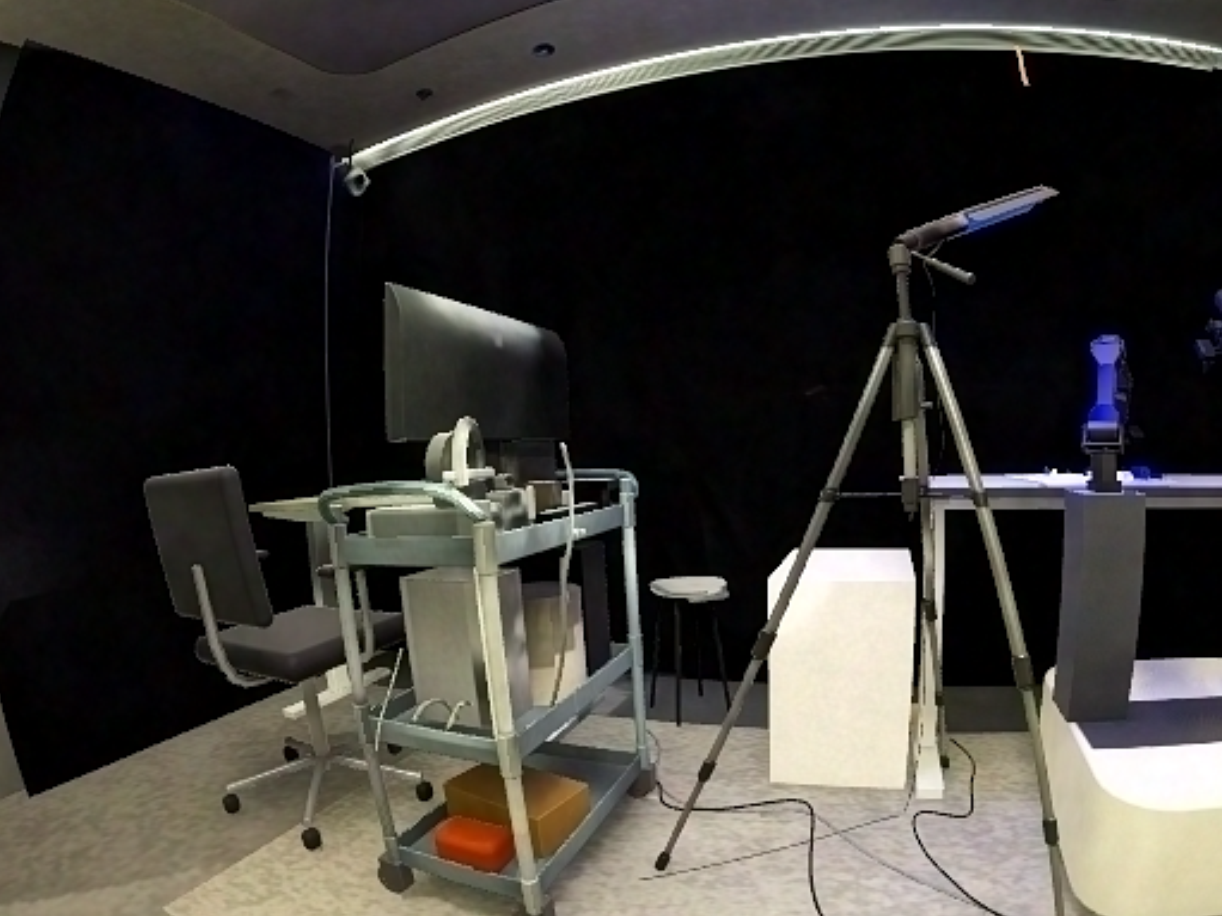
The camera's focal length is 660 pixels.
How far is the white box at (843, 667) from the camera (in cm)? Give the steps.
True size ~ 35.7 cm
Edges: (770, 664), (913, 670)
Apparent size = sqrt((913 - 770)**2 + (670 - 664)**2) = 143 px
Depth = focal length * true size / apparent size = 660 * 35.7 / 143 = 164.8 cm
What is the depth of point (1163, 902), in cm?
80.0
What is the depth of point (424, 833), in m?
1.247
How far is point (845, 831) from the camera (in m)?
1.384
